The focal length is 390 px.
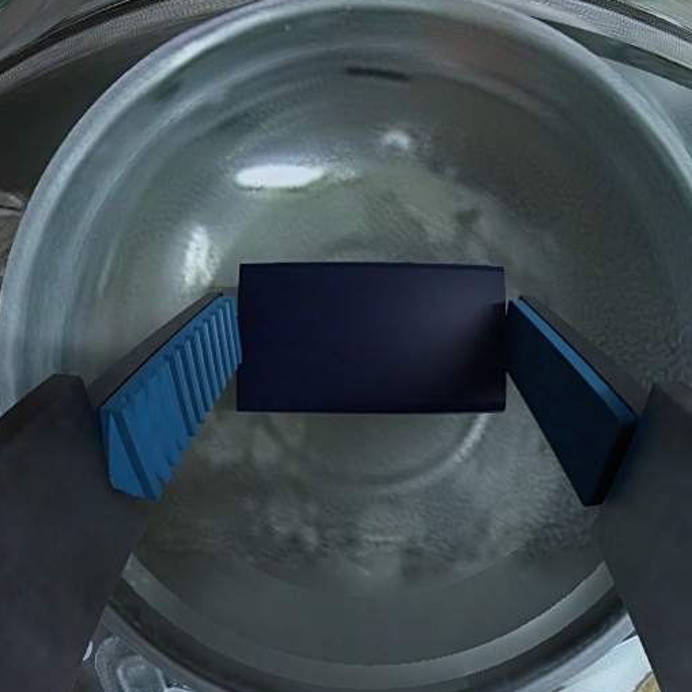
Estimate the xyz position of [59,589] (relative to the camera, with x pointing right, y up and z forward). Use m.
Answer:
(-0.034, -0.027, 0.030)

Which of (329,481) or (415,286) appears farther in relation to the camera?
(329,481)

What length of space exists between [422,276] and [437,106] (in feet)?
0.193

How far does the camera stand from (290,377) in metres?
0.089

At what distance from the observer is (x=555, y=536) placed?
90 millimetres

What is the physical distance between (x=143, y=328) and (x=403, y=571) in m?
0.105

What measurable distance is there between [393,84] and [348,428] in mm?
103

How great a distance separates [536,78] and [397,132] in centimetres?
4.6

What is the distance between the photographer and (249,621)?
3.43 inches

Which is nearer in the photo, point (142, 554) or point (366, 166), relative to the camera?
point (142, 554)

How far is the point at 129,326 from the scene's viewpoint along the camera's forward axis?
0.347ft

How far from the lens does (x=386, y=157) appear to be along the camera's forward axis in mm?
111

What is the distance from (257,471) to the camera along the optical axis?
0.111m

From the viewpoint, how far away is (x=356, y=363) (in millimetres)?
87

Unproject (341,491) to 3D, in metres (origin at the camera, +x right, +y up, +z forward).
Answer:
(-0.002, -0.043, 0.110)

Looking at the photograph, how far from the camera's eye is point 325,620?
0.299 feet

